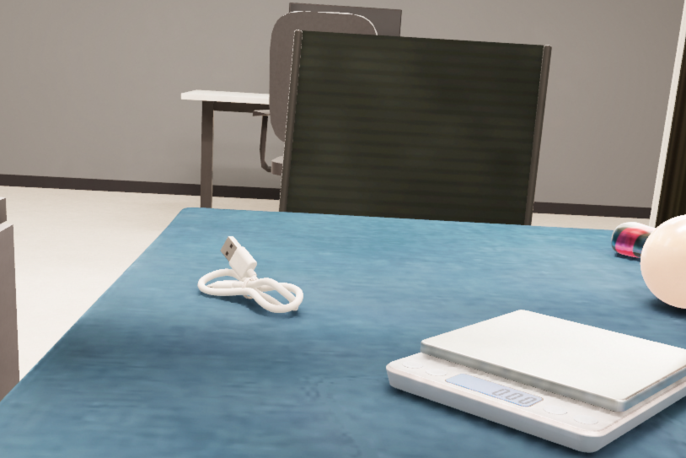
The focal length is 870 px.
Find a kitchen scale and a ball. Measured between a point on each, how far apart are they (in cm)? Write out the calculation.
Kitchen scale: at (610, 395), depth ≈ 35.1 cm
Ball: at (678, 266), depth ≈ 55.0 cm
Offset across the image ≈ 12.5 cm
Depth offset = 55.0 - 35.1 = 19.9 cm
Total distance = √(offset across the image² + depth offset²) = √(12.5² + 19.9²) = 23.5 cm
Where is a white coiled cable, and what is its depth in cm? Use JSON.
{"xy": [242, 264], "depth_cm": 53.1}
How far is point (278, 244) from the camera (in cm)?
70.9
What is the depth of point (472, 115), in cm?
169.9
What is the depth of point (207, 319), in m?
0.49
